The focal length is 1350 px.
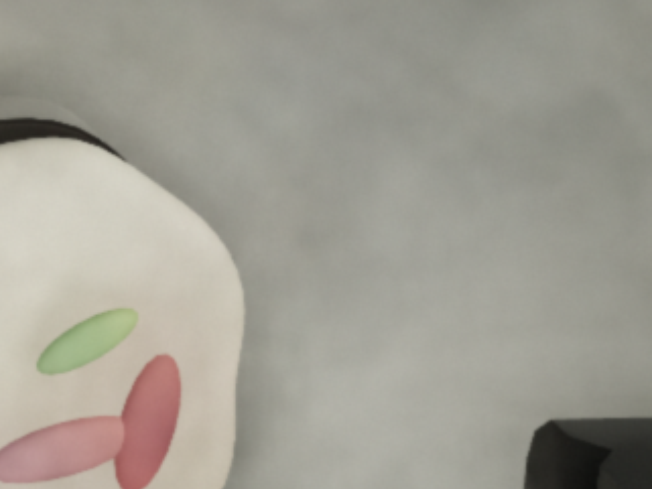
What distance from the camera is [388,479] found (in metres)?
0.13

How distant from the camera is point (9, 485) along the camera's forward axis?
0.10 metres

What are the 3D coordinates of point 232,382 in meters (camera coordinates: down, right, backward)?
(0.011, -0.007, -0.103)

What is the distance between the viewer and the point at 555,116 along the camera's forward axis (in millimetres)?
118

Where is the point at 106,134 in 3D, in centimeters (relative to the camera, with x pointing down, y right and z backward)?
(-1.0, -2.0, -12.4)

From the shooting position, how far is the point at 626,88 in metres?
0.11

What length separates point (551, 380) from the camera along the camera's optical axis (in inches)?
4.89

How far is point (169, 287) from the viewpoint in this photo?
0.10m

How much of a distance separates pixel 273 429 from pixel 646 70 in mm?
47

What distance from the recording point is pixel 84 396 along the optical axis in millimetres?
99

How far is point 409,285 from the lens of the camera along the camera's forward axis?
128mm

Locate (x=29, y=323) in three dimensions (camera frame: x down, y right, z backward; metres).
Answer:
(0.006, -0.022, -0.097)

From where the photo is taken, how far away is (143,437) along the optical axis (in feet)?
0.33
